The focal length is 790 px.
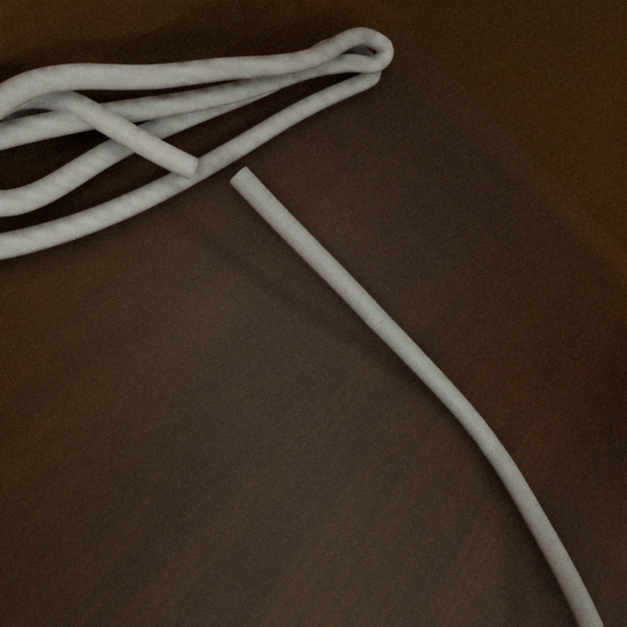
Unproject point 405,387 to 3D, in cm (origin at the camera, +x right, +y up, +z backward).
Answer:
(3.2, -2.6, -27.5)

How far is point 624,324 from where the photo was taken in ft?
1.188

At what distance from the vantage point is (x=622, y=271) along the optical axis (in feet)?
1.255

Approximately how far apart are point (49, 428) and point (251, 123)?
14.5 cm

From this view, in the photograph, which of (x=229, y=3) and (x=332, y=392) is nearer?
(x=332, y=392)

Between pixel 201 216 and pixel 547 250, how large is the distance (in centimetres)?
17.2

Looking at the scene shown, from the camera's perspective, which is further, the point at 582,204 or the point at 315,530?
the point at 582,204

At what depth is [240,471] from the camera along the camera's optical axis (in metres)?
0.227

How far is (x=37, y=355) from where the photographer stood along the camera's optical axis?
21.3 cm

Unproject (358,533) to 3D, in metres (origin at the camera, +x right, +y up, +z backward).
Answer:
(0.014, -0.066, -0.237)

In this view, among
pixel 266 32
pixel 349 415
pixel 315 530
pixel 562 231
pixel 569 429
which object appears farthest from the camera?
pixel 562 231

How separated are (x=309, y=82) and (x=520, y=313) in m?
0.130

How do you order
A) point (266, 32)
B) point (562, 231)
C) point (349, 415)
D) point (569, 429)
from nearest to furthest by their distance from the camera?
point (349, 415), point (569, 429), point (266, 32), point (562, 231)

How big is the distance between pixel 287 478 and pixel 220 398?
0.101ft

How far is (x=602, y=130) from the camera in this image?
1.202 feet

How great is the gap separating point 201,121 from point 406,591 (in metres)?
0.168

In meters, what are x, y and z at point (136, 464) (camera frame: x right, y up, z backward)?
(-0.048, -0.040, -0.213)

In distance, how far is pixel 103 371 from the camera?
0.221m

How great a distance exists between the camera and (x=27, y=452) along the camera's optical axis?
0.655 ft

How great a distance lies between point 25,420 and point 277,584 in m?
0.080

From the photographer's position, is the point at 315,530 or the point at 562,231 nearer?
the point at 315,530

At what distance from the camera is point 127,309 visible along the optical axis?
0.234 metres

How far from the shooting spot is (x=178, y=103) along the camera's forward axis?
0.256m
